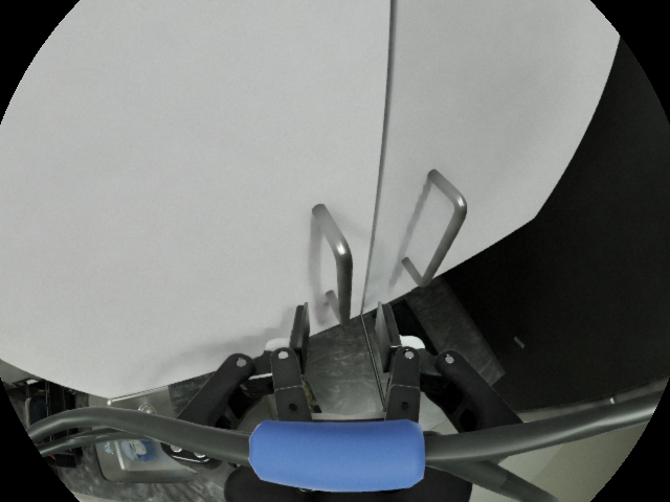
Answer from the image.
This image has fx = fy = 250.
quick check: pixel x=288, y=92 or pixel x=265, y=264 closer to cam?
pixel x=288, y=92
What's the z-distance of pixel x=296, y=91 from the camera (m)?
0.07
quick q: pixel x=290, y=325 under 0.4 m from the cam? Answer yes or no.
yes
